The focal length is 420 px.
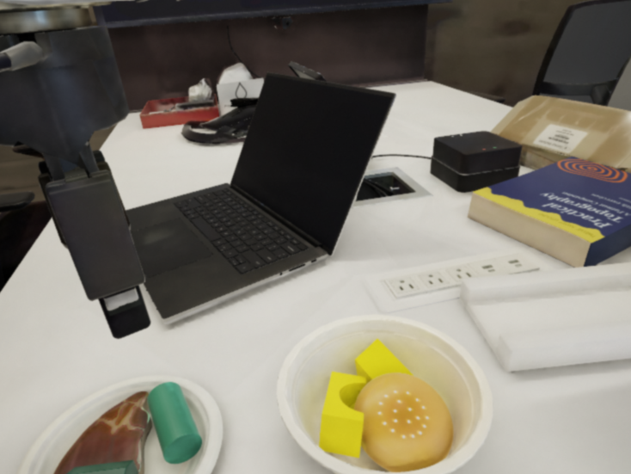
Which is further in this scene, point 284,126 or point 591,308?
point 284,126

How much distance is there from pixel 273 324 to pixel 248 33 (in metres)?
1.371

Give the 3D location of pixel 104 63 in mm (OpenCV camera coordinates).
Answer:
(-107, -88, 212)

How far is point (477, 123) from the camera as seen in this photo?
1.143 m

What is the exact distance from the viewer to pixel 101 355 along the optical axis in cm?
43.8

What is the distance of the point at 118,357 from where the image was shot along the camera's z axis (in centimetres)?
43.5

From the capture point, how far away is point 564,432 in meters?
0.334

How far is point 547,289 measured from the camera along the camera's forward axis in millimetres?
466

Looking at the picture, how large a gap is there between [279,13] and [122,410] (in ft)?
4.701

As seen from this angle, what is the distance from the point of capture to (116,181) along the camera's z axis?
0.911 meters

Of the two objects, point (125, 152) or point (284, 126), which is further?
point (125, 152)

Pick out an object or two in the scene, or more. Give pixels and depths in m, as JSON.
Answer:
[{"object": "laptop", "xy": [247, 236], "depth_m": 0.621}, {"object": "yellow arch block", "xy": [347, 388], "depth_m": 0.337}, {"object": "black box", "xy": [468, 165], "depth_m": 0.723}, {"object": "green toy block", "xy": [180, 427], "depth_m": 0.320}, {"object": "white tray", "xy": [574, 304], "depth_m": 0.452}]

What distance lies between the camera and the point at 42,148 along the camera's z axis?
0.653ft

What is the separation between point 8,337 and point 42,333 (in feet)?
0.123

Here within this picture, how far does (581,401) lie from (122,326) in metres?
0.366

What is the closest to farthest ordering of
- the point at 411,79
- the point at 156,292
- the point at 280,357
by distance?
the point at 280,357
the point at 156,292
the point at 411,79

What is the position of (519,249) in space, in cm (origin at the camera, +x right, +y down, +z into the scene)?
(27.5, 1.6, 57.3)

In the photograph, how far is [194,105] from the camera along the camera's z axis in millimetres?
1412
